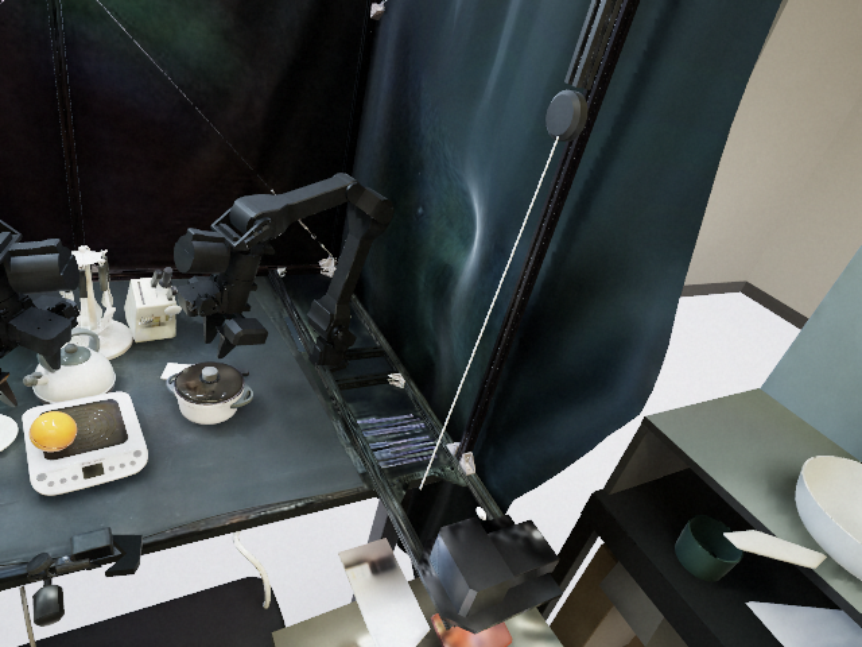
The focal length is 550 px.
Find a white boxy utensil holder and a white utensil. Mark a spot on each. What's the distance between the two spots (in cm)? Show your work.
White boxy utensil holder: at (142, 297), depth ≈ 110.5 cm
White utensil: at (754, 538), depth ≈ 76.6 cm
Gap in the image plane ≈ 108.5 cm
Depth gap = 110.5 - 76.6 = 33.9 cm
Straight-line distance = sqrt(gap in the image plane^2 + depth gap^2) = sqrt(108.5^2 + 33.9^2) = 113.7 cm
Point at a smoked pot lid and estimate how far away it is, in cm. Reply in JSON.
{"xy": [197, 383], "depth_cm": 98.5}
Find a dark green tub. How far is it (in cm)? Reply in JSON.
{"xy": [711, 560], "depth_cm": 94.4}
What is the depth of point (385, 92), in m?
1.218
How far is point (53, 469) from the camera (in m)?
0.822
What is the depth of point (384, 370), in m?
1.264
